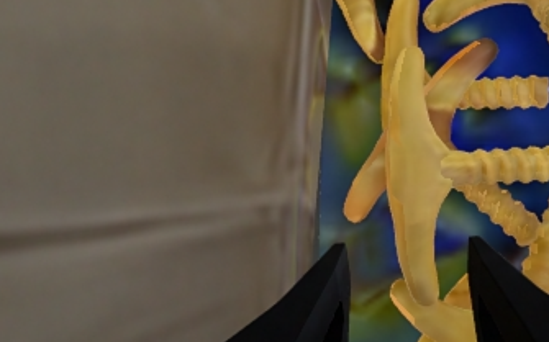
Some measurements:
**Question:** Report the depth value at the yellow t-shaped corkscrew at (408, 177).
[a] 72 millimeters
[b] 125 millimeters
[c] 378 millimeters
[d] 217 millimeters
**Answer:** b

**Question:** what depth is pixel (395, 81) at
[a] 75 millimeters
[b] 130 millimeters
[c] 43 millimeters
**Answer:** b

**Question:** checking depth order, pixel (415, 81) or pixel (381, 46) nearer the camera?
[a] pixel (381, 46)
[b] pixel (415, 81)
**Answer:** b

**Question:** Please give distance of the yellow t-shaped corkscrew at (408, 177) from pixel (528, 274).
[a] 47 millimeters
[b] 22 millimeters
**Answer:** a

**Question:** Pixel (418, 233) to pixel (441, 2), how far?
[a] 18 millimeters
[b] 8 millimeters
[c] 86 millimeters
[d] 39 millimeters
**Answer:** c

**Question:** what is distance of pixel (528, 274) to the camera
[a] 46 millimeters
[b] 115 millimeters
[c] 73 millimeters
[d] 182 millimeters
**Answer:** b

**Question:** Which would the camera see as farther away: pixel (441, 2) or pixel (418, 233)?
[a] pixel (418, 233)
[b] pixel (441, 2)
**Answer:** b

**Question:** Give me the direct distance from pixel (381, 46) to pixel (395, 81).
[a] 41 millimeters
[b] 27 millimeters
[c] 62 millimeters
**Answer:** a

